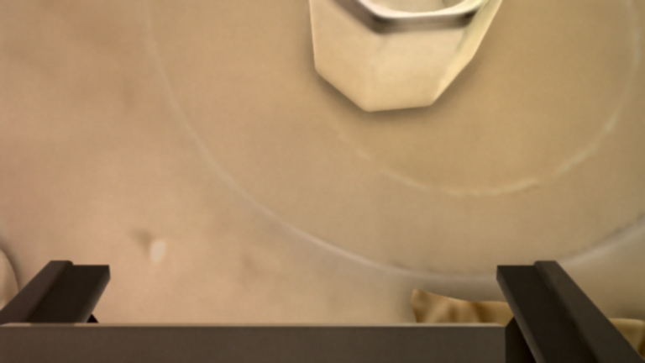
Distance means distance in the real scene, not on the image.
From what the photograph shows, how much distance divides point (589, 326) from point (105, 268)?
0.091m

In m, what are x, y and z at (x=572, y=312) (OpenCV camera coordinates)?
(0.043, 0.023, 0.134)

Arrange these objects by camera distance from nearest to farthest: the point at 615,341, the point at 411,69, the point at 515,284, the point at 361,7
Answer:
the point at 615,341 → the point at 515,284 → the point at 361,7 → the point at 411,69

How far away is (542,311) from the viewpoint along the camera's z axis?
13.6 centimetres

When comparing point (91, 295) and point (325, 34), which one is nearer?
point (91, 295)

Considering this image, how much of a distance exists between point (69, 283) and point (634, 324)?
227 mm

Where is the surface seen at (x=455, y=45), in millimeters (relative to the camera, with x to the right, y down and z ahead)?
(46, -46, 266)

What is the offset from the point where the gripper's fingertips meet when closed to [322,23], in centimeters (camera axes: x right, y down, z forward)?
(0.4, -7.9, 10.9)

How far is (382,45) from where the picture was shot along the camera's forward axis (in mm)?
260

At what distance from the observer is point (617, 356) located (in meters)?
0.121

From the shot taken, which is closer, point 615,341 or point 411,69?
point 615,341

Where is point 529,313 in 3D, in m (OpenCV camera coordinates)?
(0.036, 0.023, 0.136)

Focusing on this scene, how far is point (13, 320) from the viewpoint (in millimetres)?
131

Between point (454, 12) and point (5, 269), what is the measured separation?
0.207 metres

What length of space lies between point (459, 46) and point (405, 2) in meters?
0.081

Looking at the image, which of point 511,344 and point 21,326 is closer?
point 21,326

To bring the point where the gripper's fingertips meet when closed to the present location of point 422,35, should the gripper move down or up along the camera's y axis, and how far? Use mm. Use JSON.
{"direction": "up", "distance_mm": 70}

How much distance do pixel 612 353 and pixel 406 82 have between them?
0.192 m

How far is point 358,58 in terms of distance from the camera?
28.4cm

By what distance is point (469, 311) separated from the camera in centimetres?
29.1

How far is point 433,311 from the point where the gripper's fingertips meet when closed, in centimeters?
13.1

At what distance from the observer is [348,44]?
278 mm

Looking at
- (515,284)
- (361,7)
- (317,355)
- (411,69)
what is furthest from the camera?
(411,69)

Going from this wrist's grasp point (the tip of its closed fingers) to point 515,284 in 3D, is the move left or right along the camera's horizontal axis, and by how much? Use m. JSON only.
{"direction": "right", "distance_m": 0.040}

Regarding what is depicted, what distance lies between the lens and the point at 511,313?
290 mm

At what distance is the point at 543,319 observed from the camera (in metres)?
0.134
